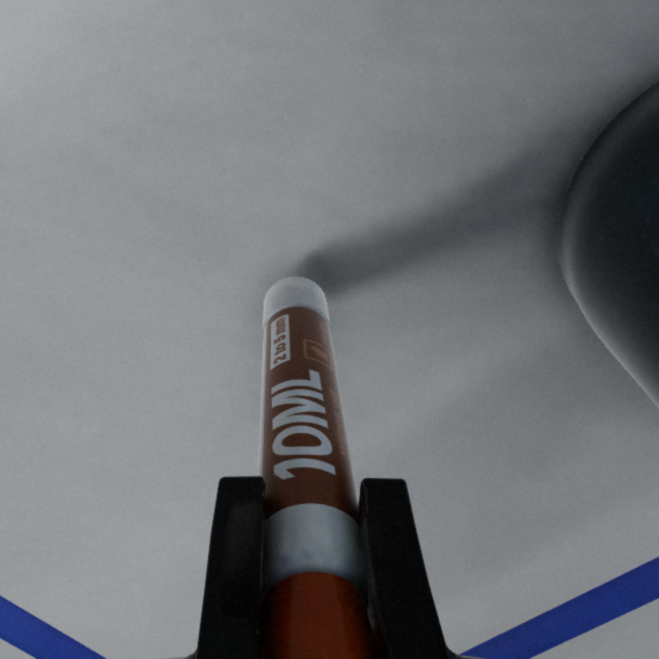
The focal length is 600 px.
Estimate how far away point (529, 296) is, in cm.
18.8
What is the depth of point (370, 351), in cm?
19.7
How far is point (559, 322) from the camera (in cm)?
19.2
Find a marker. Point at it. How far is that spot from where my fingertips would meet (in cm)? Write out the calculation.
Where the fingertips would meet: at (309, 518), depth ≈ 9.9 cm
Marker: at (296, 494), depth ≈ 9.4 cm
Ahead = object depth − fingertip depth = 9.4 − 9.9 = -0.5 cm
Right of the fingertips ≈ -0.2 cm
Down from the fingertips ≈ -0.6 cm
Straight-line distance = √(ahead² + right² + down²) = √((-0.5)² + (-0.2)² + (-0.6)²) = 0.8 cm
